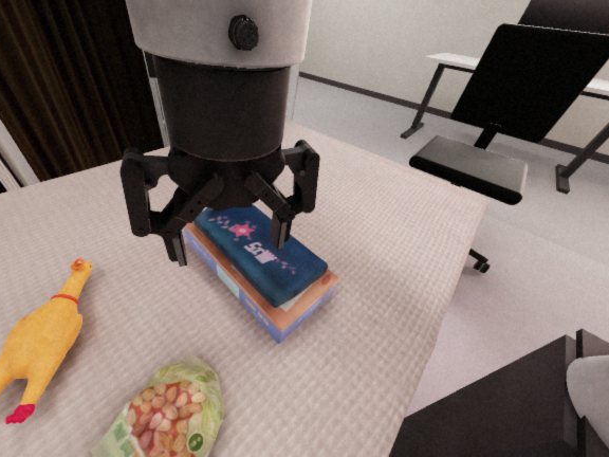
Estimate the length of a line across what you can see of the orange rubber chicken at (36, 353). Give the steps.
Physical size: about 5.4 cm
Edges: (7, 335), (58, 367)
Size in pixels = sqrt((58 - 7)^2 + (367 - 335)^2) = 60 px
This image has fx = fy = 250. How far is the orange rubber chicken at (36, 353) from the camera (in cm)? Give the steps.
Depth = focal length * physical size / size in pixels = 250 * 5.4 / 60 = 22.5 cm
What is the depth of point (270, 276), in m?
0.264
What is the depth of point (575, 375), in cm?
26.1
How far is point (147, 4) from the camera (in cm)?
9.7
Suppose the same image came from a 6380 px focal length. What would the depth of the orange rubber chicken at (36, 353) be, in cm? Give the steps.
Depth = focal length * physical size / size in pixels = 6380 * 5.4 / 60 = 574.2 cm
